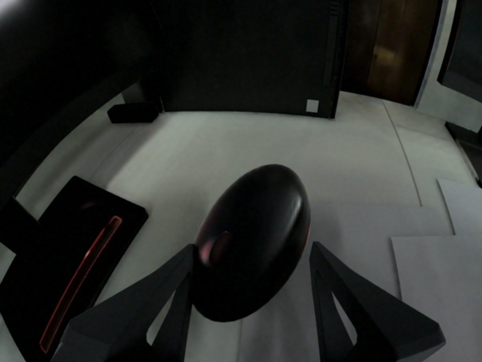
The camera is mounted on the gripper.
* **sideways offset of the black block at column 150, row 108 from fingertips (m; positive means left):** 0.175
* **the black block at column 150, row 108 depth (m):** 0.317
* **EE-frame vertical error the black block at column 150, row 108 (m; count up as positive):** 0.042
